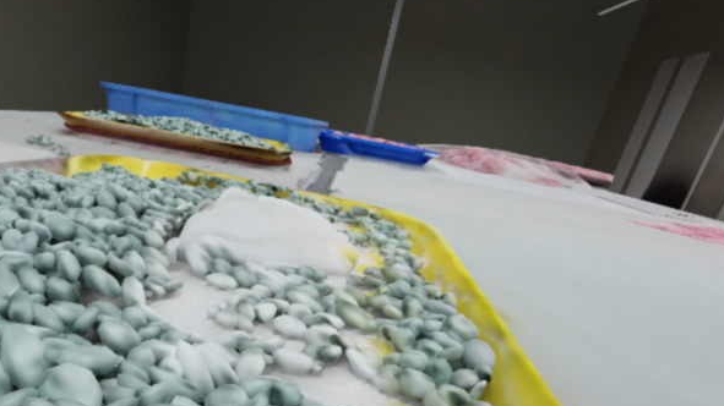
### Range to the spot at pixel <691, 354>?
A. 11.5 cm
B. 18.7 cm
B

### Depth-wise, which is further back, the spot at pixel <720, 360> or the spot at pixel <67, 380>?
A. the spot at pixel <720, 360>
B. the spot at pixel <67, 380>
A

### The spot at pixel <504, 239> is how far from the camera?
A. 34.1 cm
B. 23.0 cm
A

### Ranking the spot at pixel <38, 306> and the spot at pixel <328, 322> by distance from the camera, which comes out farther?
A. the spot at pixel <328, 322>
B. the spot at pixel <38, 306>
A

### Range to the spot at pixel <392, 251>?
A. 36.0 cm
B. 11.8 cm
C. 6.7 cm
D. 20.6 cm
D

